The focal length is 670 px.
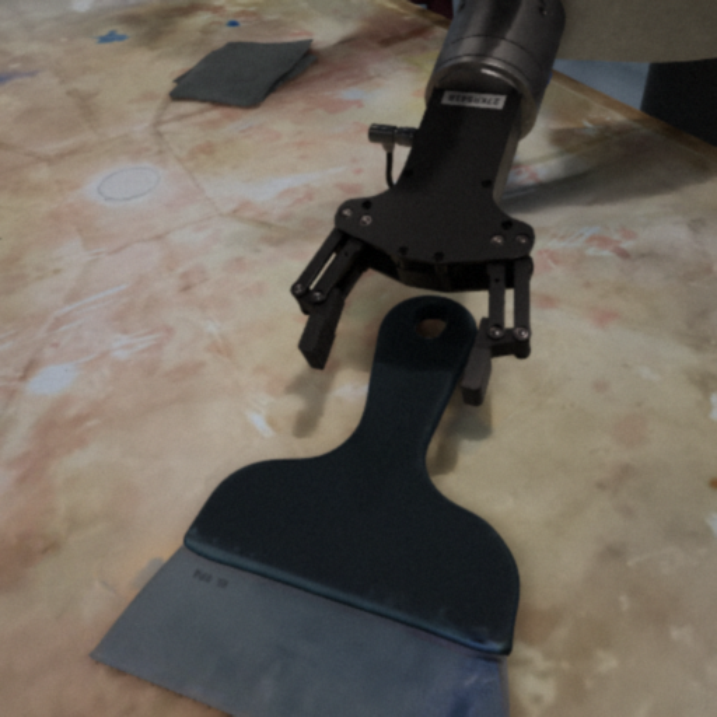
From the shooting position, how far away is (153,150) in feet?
1.916

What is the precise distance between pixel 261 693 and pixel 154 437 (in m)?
0.148

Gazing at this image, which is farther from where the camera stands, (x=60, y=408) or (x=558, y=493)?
(x=60, y=408)

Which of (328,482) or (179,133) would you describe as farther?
(179,133)

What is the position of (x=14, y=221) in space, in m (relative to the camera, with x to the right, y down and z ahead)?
(-0.265, -0.105, 0.519)

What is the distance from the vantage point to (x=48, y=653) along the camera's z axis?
274 millimetres

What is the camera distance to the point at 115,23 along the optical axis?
2.759 feet

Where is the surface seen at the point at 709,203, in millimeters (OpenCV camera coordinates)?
(238, -105, 456)

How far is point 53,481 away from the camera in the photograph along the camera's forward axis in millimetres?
336

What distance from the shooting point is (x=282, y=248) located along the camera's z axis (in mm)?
462

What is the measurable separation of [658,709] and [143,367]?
0.986 ft

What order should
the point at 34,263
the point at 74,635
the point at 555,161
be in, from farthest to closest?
the point at 555,161 > the point at 34,263 > the point at 74,635

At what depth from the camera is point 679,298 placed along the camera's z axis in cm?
39.1

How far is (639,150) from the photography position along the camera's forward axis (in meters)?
0.513

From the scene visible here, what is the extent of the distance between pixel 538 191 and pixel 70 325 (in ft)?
1.090

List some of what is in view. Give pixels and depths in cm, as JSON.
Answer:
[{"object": "black scraper", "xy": [354, 548], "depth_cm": 28.6}, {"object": "white cap", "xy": [125, 179], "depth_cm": 55.1}]

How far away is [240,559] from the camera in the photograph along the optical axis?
0.945ft

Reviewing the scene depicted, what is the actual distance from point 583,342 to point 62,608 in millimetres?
289
